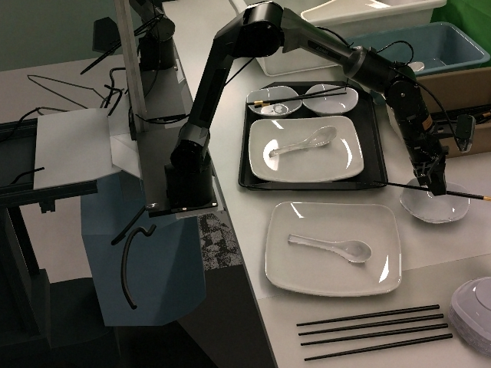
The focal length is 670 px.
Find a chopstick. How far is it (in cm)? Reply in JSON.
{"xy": [402, 321], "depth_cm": 108.2}
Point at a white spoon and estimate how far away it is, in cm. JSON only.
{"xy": [357, 255], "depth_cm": 119.5}
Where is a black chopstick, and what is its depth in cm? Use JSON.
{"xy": [482, 198], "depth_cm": 123.0}
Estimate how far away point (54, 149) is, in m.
1.57
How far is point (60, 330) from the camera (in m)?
1.85
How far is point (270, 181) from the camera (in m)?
1.36
